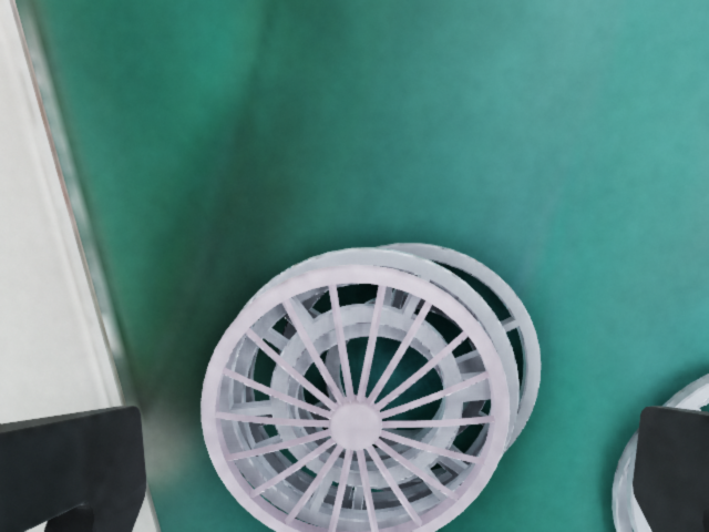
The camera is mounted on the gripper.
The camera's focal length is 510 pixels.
- how far to strafe and how far to raise or lower to aim at the white ring @ <431, 253>
Answer in metres. Just the number. Positive means right and up.
= [+0.009, +0.025]
- Are my fingertips within 0.05 m of the spot at pixel <62, 22>? Yes or no?
= No
- Looking down the gripper's axis, how far ahead of the tips is the white ring @ <431, 253> (metres)? Just the number.
= 0.026
- Does the end effector have to travel left to line up with the spot at pixel <569, 279>? Yes or no?
= No
- left or right for the spot at pixel <145, 406>
= left
- 0.01 m forward along the gripper axis — would that still leave it short of the spot at pixel <569, 279>? Yes or no?
= Yes
- In the robot's wrist image, does the tool tip move up or down to aim at the spot at pixel <569, 279>?
= up
